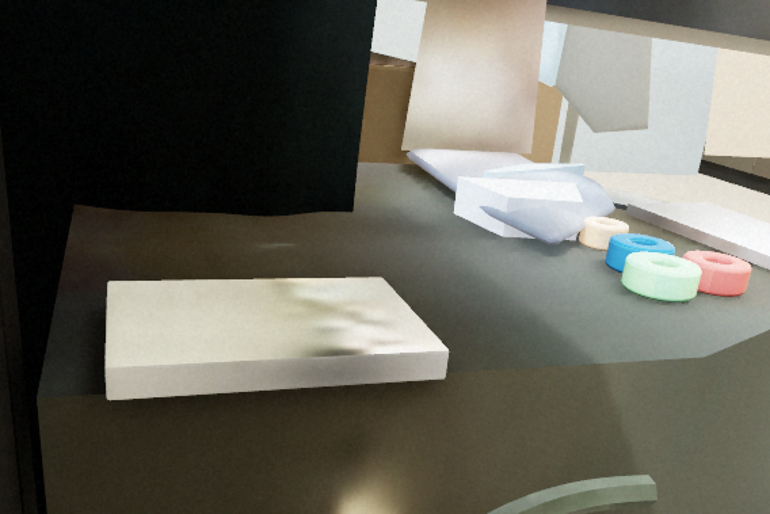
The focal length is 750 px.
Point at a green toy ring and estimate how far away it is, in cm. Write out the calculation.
Location: (637, 274)
Opposite edges: (623, 269), (698, 284)
Size in the image = √((698 − 623)² + (284 − 269)²) = 76 px
Actual size ≈ 3.7 cm
Depth = focal length × actual size ÷ size in the image = 750 × 3.7 ÷ 76 = 36.5 cm
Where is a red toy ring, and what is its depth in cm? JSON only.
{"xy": [716, 270], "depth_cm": 39.1}
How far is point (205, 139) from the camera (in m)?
0.434
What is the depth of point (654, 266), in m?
0.379
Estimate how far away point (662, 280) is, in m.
0.374
